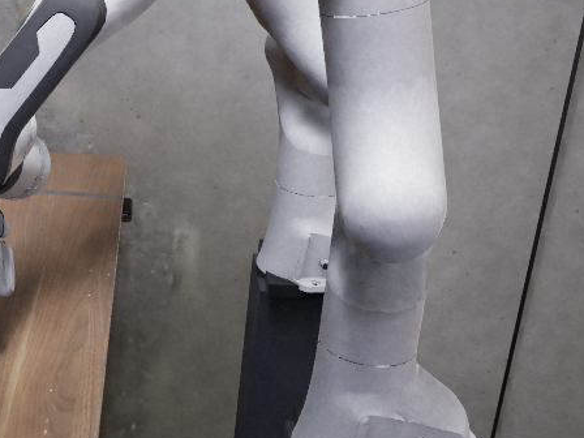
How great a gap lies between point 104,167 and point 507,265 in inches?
34.00

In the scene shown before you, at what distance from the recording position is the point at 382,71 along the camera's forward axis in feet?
3.696

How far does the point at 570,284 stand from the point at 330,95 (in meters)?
1.402

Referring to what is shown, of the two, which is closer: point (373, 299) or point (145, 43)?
point (373, 299)

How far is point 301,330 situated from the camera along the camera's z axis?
1778mm

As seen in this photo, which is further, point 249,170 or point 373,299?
point 249,170

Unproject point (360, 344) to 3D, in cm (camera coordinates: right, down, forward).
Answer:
(7.3, 13.6, 124.3)

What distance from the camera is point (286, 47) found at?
1603 millimetres

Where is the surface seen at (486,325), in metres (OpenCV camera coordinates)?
(0.408, 0.224, 2.459)

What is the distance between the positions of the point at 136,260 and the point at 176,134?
0.285 m

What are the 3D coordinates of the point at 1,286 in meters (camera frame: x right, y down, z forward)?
(-0.370, 0.087, 1.415)

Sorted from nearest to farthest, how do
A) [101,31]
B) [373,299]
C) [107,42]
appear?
[101,31] → [373,299] → [107,42]

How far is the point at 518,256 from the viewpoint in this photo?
240.6 centimetres

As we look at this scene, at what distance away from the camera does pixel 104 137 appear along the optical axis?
2.218 meters

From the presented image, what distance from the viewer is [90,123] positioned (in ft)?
7.231

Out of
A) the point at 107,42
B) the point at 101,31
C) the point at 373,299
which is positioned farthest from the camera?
the point at 107,42

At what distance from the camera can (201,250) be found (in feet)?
7.645

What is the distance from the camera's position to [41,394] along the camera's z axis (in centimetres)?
139.4

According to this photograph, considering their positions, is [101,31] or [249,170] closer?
[101,31]

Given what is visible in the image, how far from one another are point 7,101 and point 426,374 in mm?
581

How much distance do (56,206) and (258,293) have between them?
17.10 inches

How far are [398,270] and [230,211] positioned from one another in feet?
3.564

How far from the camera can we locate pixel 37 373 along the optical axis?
1438 mm
